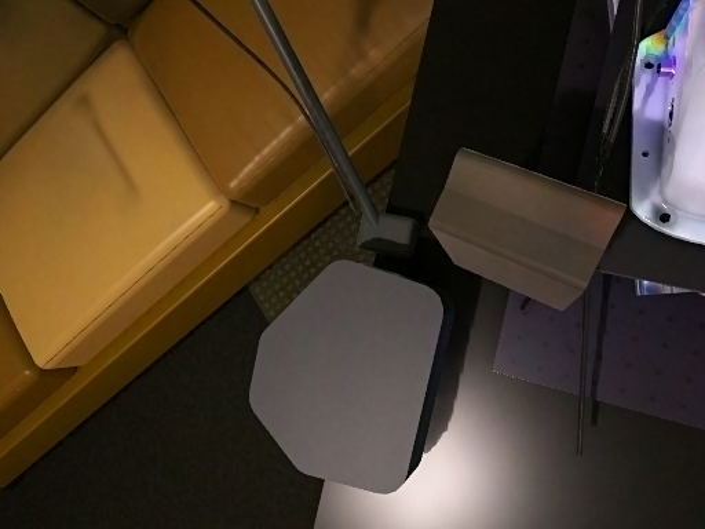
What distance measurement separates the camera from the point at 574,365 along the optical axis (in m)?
0.549

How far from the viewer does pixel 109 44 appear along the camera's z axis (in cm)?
126.3

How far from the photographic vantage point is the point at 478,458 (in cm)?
59.4

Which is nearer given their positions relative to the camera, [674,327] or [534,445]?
[674,327]

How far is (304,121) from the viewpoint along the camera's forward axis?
3.382 feet

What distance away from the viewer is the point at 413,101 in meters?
0.643

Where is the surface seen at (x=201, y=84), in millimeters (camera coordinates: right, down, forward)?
(-293, -350, 1098)

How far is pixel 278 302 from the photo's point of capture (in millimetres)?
1500

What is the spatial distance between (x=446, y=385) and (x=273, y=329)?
197 mm

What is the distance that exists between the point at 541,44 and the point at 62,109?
1.055m

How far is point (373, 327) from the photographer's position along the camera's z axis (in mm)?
538

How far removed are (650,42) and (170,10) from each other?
38.36 inches

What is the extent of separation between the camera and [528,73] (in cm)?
60.3

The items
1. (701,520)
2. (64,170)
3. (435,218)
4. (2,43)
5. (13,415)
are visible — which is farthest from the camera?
(13,415)

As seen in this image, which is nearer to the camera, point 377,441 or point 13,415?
point 377,441

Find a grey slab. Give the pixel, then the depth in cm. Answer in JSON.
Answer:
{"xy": [343, 365], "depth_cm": 54.5}

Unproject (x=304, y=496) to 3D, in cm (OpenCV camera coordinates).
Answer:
(-12.1, 59.3, 144.2)

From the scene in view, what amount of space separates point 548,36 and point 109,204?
0.896 metres
